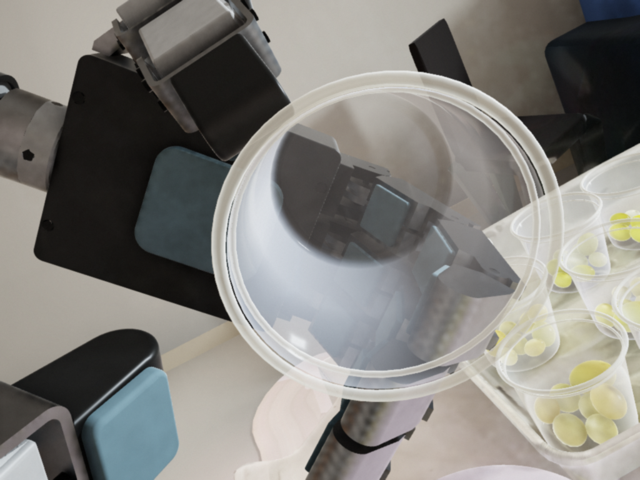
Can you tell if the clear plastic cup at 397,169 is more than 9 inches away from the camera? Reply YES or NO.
NO.

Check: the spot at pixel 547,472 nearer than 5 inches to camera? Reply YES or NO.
NO.

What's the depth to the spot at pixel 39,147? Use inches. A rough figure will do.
That's 10 inches.

